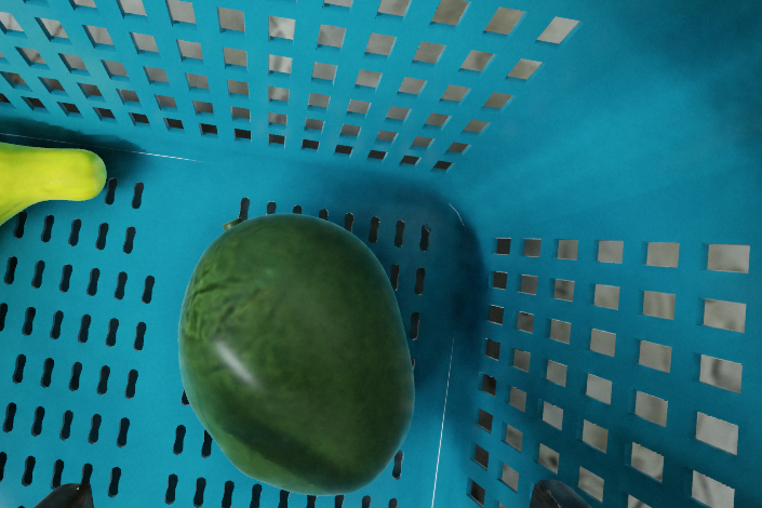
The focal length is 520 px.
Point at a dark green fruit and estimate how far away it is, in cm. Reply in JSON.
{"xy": [261, 382], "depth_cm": 11.5}
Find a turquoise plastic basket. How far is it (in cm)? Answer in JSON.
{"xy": [753, 79], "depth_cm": 9.2}
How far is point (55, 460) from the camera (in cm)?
16.4
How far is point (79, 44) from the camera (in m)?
0.123
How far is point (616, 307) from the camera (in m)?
0.185
